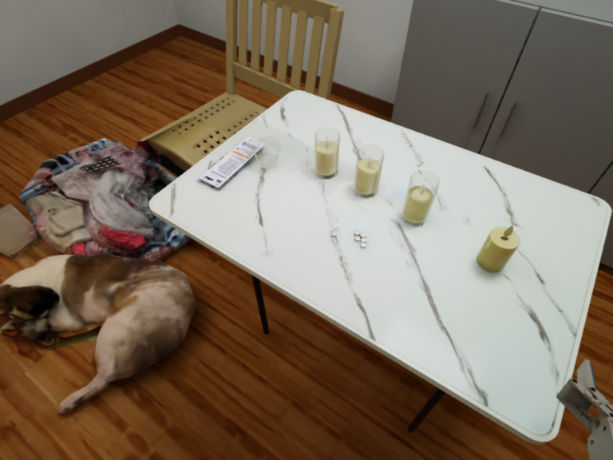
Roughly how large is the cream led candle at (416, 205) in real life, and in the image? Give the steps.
Actual size ≈ 11.0 cm
Opposite edges: (410, 225), (428, 171)
Size in pixels = √((428 - 410)² + (225 - 171)²) = 57 px
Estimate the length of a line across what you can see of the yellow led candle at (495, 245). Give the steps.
Actual size ≈ 4.9 cm
Opposite edges: (486, 239), (511, 256)
Size in pixels = √((511 - 486)² + (256 - 239)²) = 30 px
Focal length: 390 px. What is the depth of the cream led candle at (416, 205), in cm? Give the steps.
Depth = focal length × actual size / size in pixels = 390 × 11.0 / 57 = 75.3 cm
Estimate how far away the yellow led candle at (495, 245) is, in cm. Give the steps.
Depth = focal length × actual size / size in pixels = 390 × 4.9 / 30 = 63.7 cm
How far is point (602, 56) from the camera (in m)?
1.12
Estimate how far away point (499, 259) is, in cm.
66.4
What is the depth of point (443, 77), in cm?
145.2
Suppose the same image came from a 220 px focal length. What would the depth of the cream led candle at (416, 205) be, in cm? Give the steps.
Depth = focal length × actual size / size in pixels = 220 × 11.0 / 57 = 42.5 cm
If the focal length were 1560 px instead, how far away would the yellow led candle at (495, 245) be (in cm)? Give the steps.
Depth = focal length × actual size / size in pixels = 1560 × 4.9 / 30 = 254.8 cm
